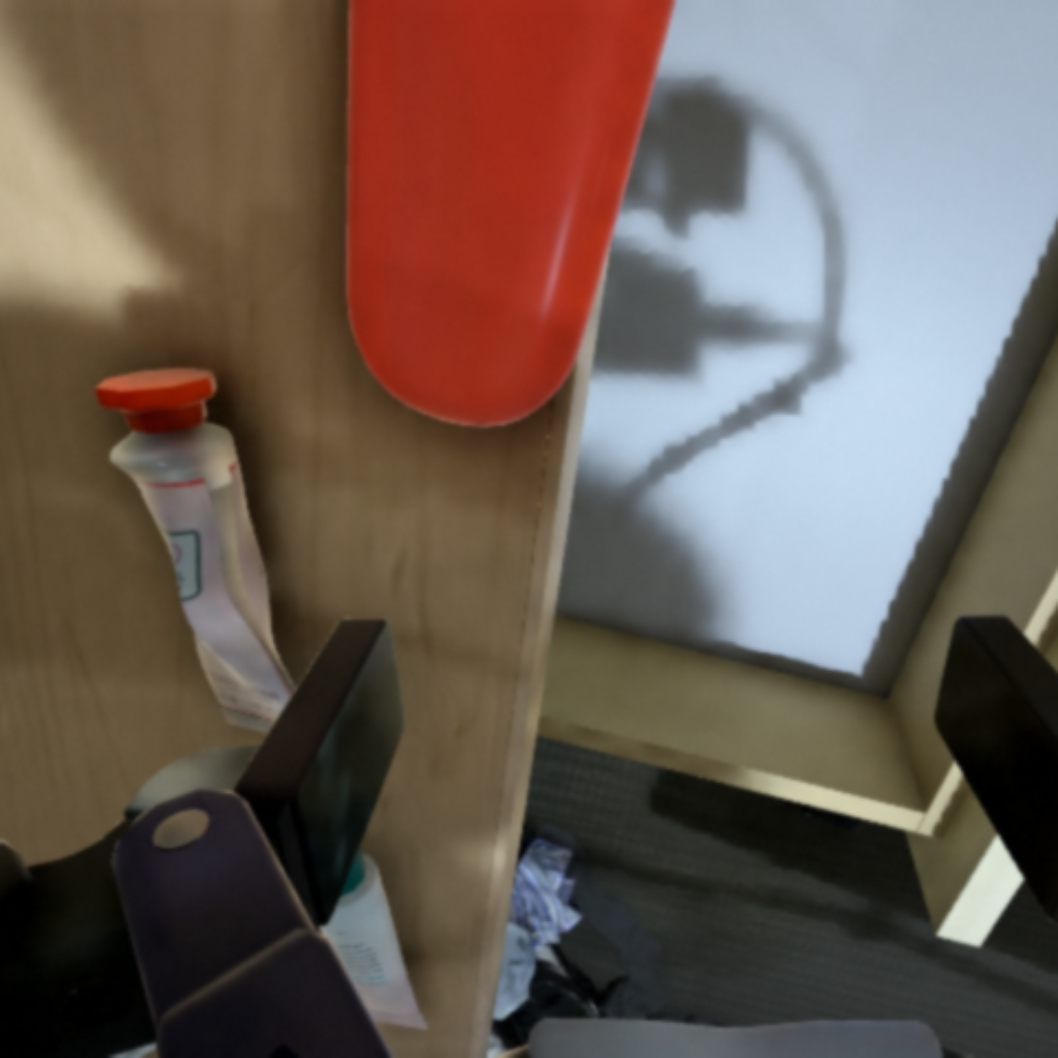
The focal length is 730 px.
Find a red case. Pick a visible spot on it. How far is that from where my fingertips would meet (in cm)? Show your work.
Where the fingertips would meet: pixel (665, 626), depth ~ 12.7 cm
Red case: pixel (530, 91), depth ~ 9.2 cm
Forward = object depth - fingertip depth = 9.2 - 12.7 = -3.5 cm
Right of the fingertips ~ -2.0 cm
Down from the fingertips ~ -7.2 cm
Total distance = sqrt(forward**2 + right**2 + down**2) = sqrt((-3.5)**2 + (-2.0)**2 + (-7.2)**2) = 8.3 cm
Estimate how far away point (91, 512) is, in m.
0.148
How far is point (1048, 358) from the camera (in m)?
0.308
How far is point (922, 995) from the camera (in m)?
1.274
